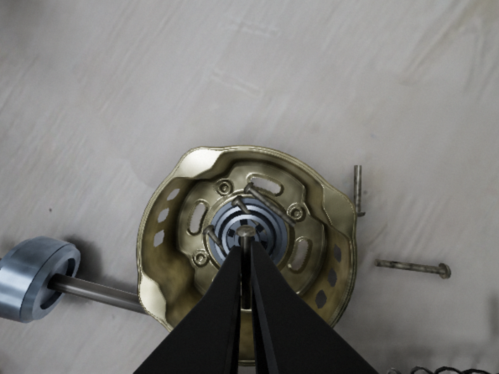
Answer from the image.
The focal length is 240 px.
Question: Before grasping the blue-grey rotor, does the gripper need to go left? True or false?
Answer: True.

Question: How far must the end effector move forward until its tips are level with the blue-grey rotor (mm)?
Answer: 7

